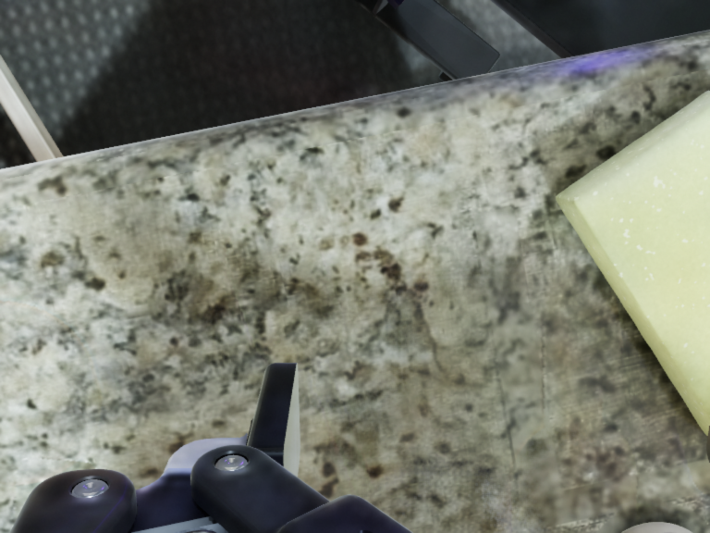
| left-right and up-down from the gripper axis to the spot at pixel <167, 252> | left: 0.10 m, up: 0.00 m |
| the spot at pixel <701, 279> side relative to gripper (left/right) | right |
| jaw tip to the spot at pixel <670, 303> distance | 0.12 m |
